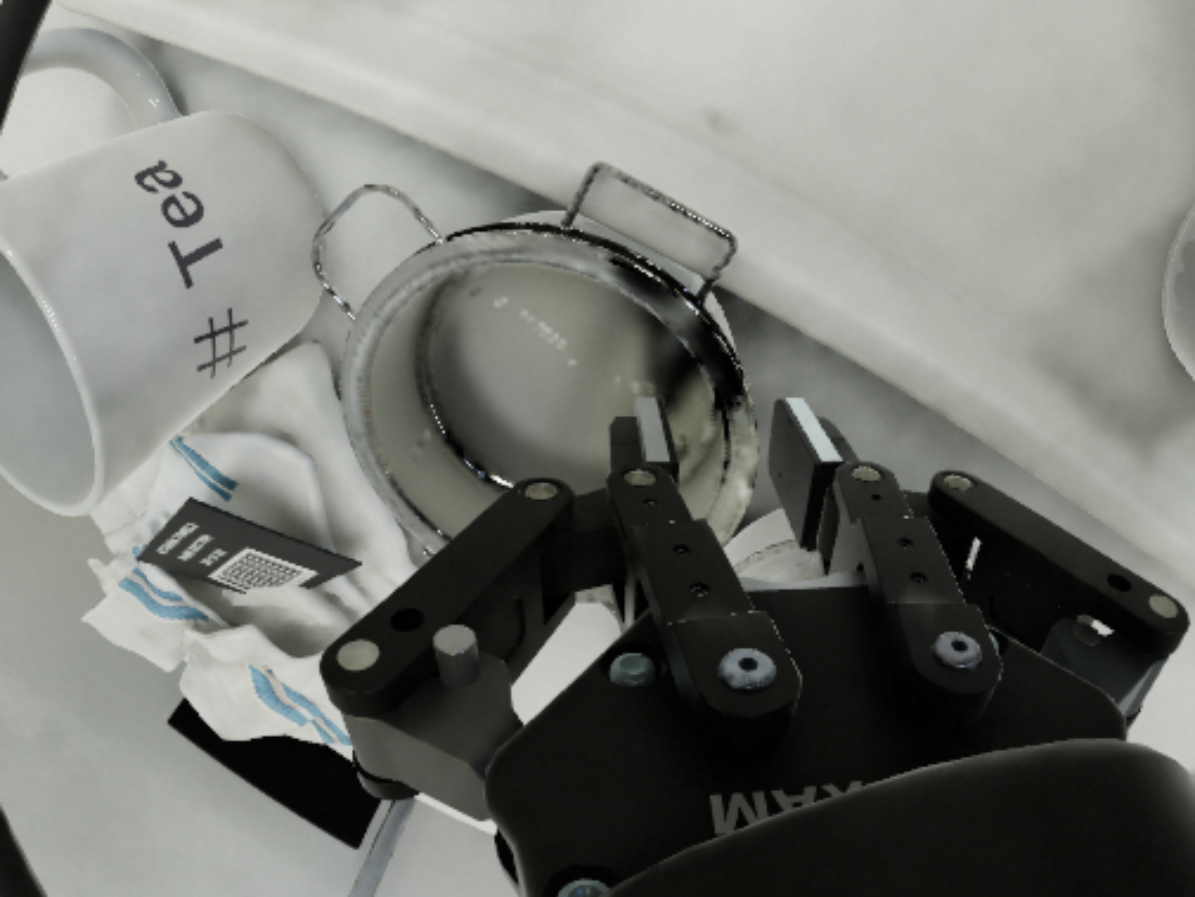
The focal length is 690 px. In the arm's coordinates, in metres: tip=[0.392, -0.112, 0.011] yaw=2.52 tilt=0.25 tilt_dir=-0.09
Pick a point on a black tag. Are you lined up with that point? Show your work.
Black tag: pixel (242, 559)
Going straight down, the gripper lands at: (717, 419)
Error right in the image ≈ -0.149 m
Error up in the image ≈ -0.060 m
Image right, in the arm's axes = (cos(yaw), sin(yaw)) = (cos(2.52), sin(2.52)) = (-0.813, 0.582)
Image up, in the arm's axes = (-sin(yaw), cos(yaw)) = (-0.582, -0.813)
Move = error right × image right + error up × image up = -0.149 × (-0.813, 0.582) + (-0.060) × (-0.582, -0.813) = (0.156, -0.038) m
Goal = tip + move = (0.392, -0.112) + (0.156, -0.038) = (0.548, -0.150) m
Length of the move = √(0.156² + (-0.038)²) = 0.161 m
Lined up (within 0.02 m)? 0.161 ≥ 0.02, so no
